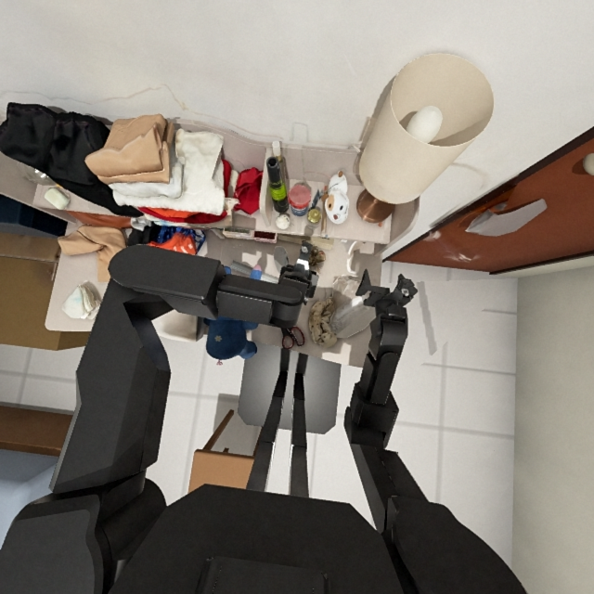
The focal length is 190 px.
Does the cream polka dot fabric band at (320,336) lie farther from the camera than the folded cream cloth at (229,209)? Answer yes or no.

Yes.

Which is nearer to the camera, would you say: the folded white cloth at (201,198) or the table lamp at (419,149)?

The table lamp.

Give the depth of point (431,496) relative to the camera.

133.3 centimeters.

What distance is there between the folded white cloth at (201,198) and the table lamp at (419,149)?

48.6 centimeters.

300 centimeters — is point (474,445) closer than that to the camera? Answer yes or no.

Yes.

Can you see whether point (56,238) or point (580,496) is farther from the camera?

Point (580,496).

